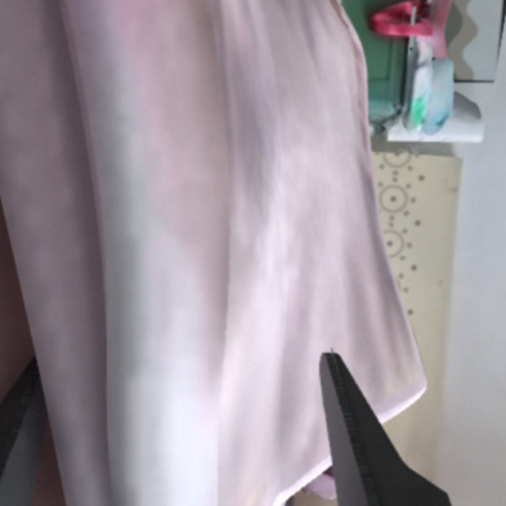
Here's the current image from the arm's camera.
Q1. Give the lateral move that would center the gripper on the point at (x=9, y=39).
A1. left 2.7 centimetres

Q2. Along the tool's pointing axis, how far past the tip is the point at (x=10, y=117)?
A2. around 0.6 centimetres

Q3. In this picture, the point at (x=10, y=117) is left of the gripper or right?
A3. left

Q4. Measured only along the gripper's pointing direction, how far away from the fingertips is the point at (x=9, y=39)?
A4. around 1.1 centimetres

